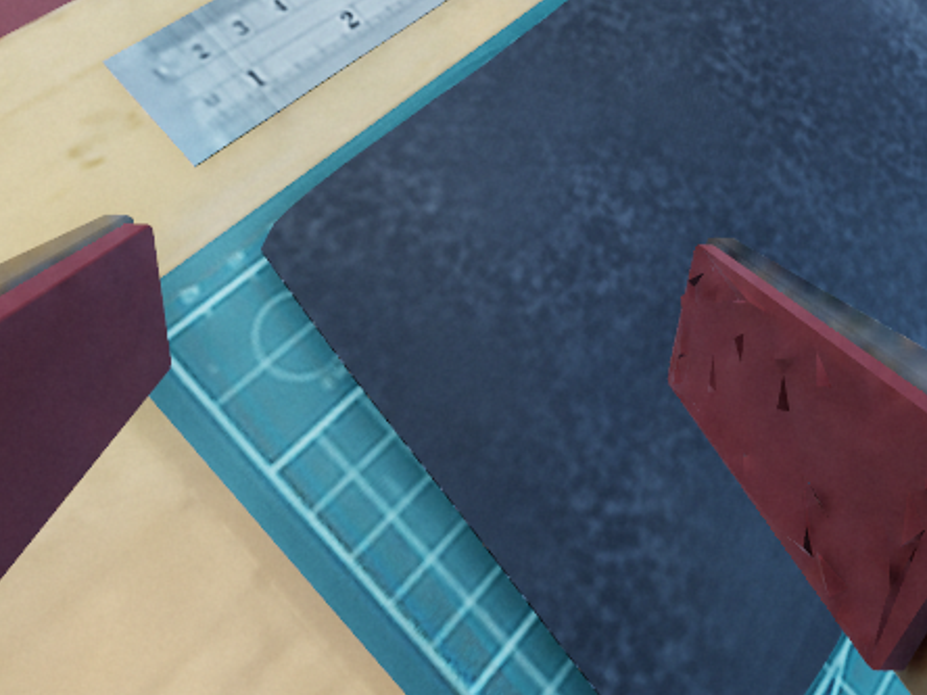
Sideways, where's point column 236, row 266 compared to the fingertips?
A: 1.4 inches to the left
B: 1.4 inches to the right
A
For alignment with the silver metal ruler at column 349, row 3, would you move the gripper left or right?
A: left
B: right
A
How far to go forward till I'm level with the silver metal ruler at column 349, row 3?
A: 0.8 inches
B: 2.8 inches
C: 1.5 inches
B
The gripper should point straight at point column 662, row 437. How far must it move in each in-plane direction?
A: 1.8 inches to the right, then 1.5 inches up
B: 1.8 inches to the left, then 1.5 inches down
C: 1.8 inches to the left, then 1.5 inches up
D: 1.8 inches to the right, then 1.5 inches down
D
Based on the hand-eye camera, up or down to aim at the silver metal ruler at column 349, row 3?
A: down
B: up
B
What advance is still needed to bring the fingertips level with point column 869, row 26?
A: 3.6 inches
B: 0.9 inches
C: 1.8 inches
D: 0.5 inches
A
How far is point column 869, row 26 displaced sideways from the gripper fingers?
A: 4.7 inches to the right
B: 4.7 inches to the left
A
